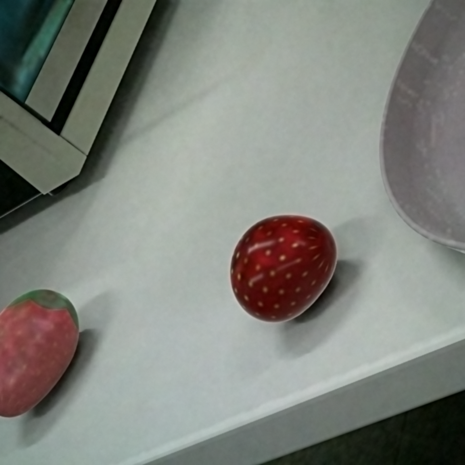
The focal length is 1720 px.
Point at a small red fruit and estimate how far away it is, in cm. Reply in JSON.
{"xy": [288, 259], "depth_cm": 65.9}
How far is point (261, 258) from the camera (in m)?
0.66
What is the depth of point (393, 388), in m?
0.62
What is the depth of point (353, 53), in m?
0.81
